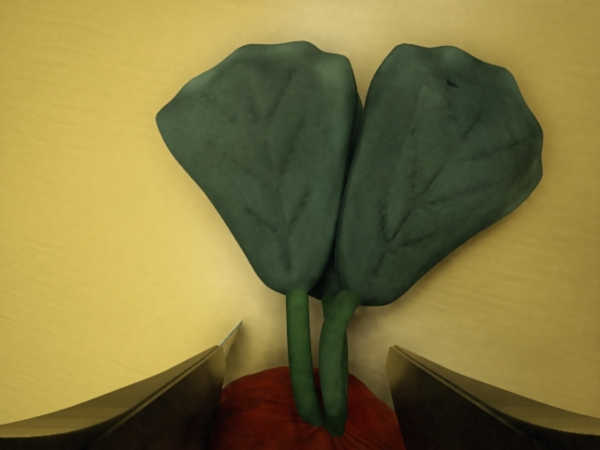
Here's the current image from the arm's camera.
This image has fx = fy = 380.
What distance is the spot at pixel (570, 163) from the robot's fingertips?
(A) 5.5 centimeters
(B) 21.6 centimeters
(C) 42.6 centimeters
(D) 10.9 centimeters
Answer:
D
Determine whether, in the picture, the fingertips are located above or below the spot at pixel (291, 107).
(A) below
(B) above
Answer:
A
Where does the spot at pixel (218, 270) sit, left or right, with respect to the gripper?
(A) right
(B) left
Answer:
B
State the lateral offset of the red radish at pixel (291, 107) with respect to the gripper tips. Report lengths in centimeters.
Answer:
Left by 0.5 centimeters.
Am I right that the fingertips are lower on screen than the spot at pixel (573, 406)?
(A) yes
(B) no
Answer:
B
